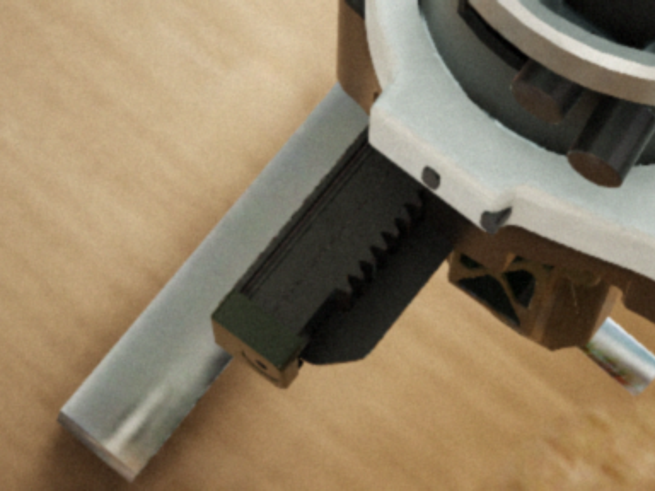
Q1. Determine the distance from pixel [345, 181] to pixel [319, 357]. Answer in cm. Leave out the unit.
A1. 2.4

Q2. What's the camera's distance to pixel [345, 181]? Answer in cm. Leave out the unit.
A2. 30.6

Q3. distance from camera to pixel [220, 229]? Answer in cm. Leave out the unit.
A3. 40.6

Q4. I'd like to know the distance between pixel [461, 200] and pixel [550, 62]. Answer in cm. Leave out the unit.
A4. 3.8

Q5. Now find how far pixel [142, 358] is from pixel [227, 343]. Answer in cm. Leave out the unit.
A5. 9.6

Q6. How far off is pixel [461, 200] from whoever took this picture? Answer in cm. Leave out the unit.
A6. 27.9

Q7. Find how much deeper pixel [319, 357] is than pixel [550, 62] in this image. Answer in cm. Leave out the unit.
A7. 6.2

